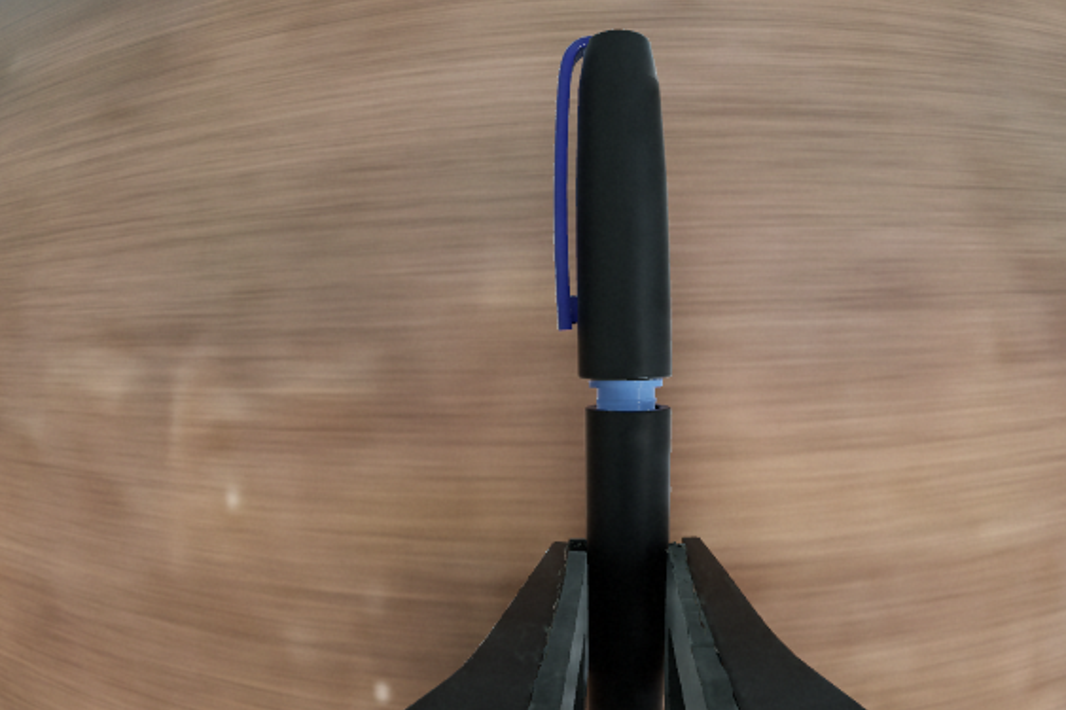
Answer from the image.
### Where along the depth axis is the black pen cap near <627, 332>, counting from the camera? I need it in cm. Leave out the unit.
8.7

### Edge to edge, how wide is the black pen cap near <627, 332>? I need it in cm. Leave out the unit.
1.7

